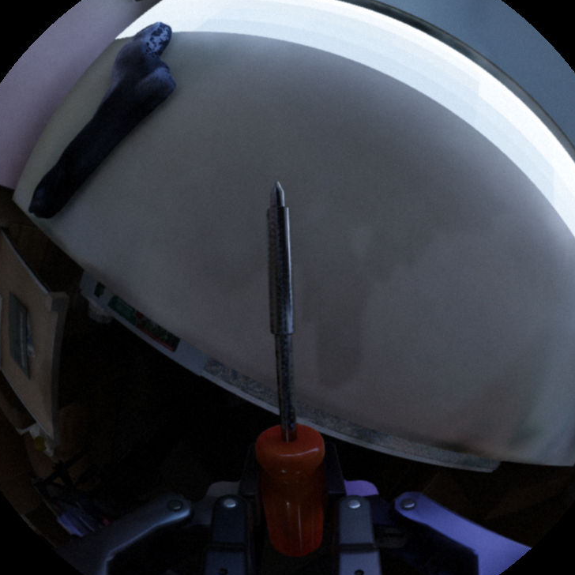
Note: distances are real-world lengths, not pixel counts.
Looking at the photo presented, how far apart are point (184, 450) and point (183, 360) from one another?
1037 mm

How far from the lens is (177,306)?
0.177 meters

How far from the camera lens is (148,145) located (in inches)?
6.97

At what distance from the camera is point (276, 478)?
0.079 m

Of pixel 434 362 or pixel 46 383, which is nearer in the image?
pixel 434 362

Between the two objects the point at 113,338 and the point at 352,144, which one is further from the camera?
the point at 113,338

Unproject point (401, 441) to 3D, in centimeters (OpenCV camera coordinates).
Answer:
(19.8, 27.1, 33.6)

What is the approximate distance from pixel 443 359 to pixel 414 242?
101mm

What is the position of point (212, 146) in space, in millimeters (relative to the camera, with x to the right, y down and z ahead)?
(-63, -118, 175)

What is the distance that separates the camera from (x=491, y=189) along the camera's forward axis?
0.543 ft

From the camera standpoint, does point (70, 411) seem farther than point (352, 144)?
Yes

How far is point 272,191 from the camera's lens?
0.086 m

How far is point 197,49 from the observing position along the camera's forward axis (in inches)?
6.85

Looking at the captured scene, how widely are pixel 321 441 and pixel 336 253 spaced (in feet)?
0.409

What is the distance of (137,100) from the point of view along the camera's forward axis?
160 millimetres

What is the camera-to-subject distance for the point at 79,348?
0.734 m

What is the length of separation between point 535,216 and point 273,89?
12.08 inches
